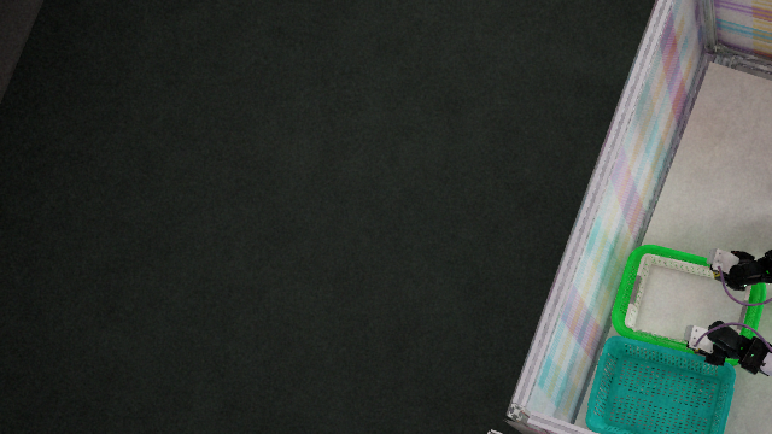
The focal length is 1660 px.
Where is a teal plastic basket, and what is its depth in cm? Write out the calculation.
Position in the image: (612, 349)
Edge pixels: (593, 381), (728, 413)
Size in pixels = √((728 - 593)² + (413 - 381)²) = 139 px
Physical size ≈ 35.8 cm
Distance from the camera = focal length × physical size / size in pixels = 1660 × 35.8 / 139 = 427.5 cm
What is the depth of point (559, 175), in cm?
543.6
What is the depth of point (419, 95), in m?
5.603
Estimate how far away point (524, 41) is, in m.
5.565
